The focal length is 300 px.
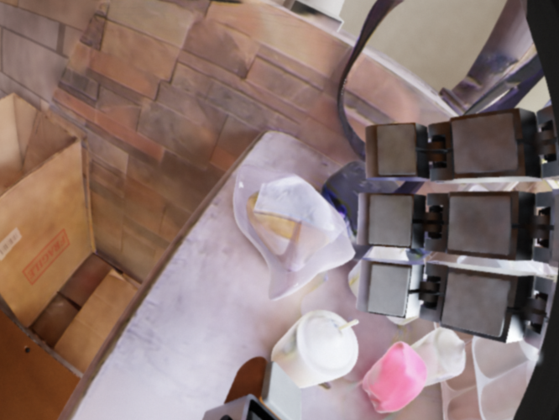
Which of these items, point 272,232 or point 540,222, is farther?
point 272,232

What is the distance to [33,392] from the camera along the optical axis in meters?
0.319

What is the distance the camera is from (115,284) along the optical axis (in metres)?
0.634

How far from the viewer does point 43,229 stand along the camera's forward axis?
0.426 meters

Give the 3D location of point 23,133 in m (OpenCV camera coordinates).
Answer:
(-0.541, -0.163, 0.470)

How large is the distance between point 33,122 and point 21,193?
0.201 metres

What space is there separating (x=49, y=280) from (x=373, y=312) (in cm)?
63.8

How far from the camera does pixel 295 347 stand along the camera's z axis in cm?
13.9

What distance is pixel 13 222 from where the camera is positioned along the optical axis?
0.341 m

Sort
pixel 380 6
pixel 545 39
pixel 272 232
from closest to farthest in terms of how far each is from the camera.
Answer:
pixel 545 39 → pixel 272 232 → pixel 380 6

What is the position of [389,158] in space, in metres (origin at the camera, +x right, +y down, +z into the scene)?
(0.056, -0.027, 0.147)

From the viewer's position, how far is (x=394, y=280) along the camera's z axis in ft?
0.479

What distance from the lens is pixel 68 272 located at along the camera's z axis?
56.8 centimetres

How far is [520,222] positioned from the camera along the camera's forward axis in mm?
105

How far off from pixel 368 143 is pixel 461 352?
0.500 feet

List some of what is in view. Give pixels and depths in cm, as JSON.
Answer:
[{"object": "cardboard box", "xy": [28, 230], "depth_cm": 38.3}, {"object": "pink candle", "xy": [388, 380], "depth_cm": 15.7}, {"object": "white candle", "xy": [305, 358], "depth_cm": 13.4}, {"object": "crumpled translucent packaging", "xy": [279, 223], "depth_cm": 20.1}]

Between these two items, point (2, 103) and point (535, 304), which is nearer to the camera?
point (535, 304)

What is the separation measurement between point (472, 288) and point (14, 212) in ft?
1.752
